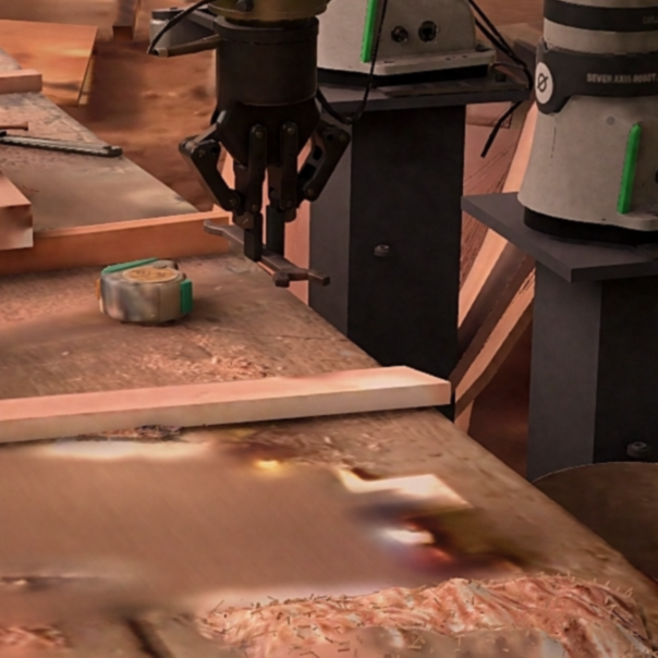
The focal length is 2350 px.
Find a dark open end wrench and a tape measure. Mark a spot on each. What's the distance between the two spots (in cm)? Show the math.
Dark open end wrench: at (287, 273), depth ≈ 173.0 cm
Tape measure: at (153, 291), depth ≈ 177.4 cm
Difference across the image ≈ 10.1 cm
Depth difference = 177.4 - 173.0 = 4.4 cm
Total distance = sqrt(difference across the image^2 + depth difference^2) = sqrt(10.1^2 + 4.4^2) = 11.0 cm
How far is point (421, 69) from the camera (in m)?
2.51
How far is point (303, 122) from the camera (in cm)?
175.5
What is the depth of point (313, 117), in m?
1.76
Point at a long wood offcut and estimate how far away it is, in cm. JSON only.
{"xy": [22, 413], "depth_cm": 155.6}
